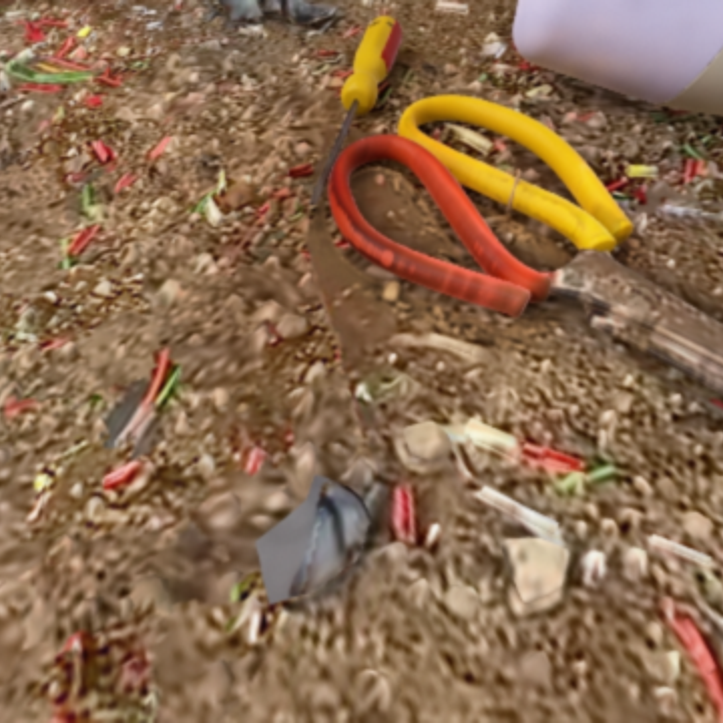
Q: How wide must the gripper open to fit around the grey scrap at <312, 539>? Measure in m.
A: 0.020 m
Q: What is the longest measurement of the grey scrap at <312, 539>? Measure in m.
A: 0.035 m
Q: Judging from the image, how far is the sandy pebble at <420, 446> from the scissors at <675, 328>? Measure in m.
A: 0.089 m
